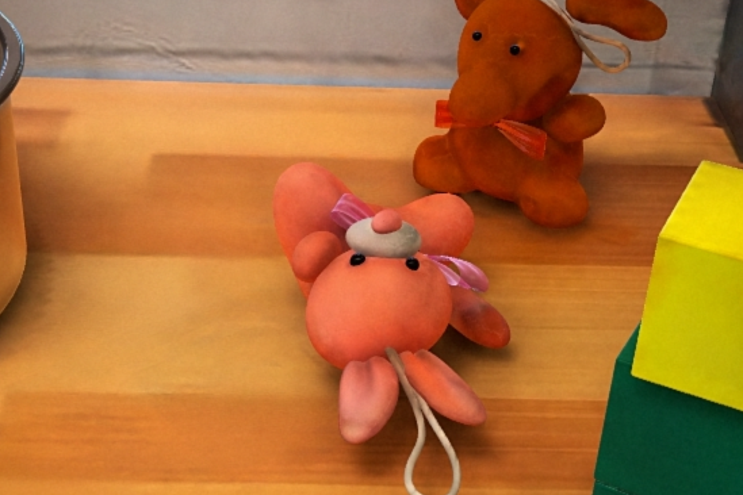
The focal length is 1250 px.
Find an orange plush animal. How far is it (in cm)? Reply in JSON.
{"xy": [531, 83], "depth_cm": 34.8}
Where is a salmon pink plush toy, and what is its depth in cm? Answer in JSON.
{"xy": [385, 318], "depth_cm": 28.2}
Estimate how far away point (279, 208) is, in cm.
30.8
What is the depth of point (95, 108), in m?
0.42
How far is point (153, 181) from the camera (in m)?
0.39
